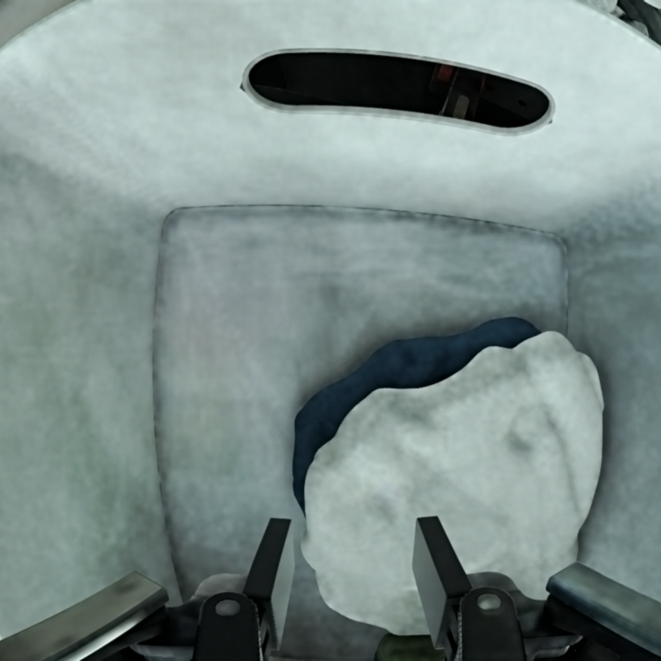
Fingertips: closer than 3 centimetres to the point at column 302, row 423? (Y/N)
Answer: N
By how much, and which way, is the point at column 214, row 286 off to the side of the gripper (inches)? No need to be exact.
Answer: 3 inches left
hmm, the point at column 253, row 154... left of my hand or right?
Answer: left
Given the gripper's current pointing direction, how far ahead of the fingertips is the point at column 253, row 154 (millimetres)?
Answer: 36 millimetres
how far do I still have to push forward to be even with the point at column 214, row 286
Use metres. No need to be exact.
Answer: 0.10 metres
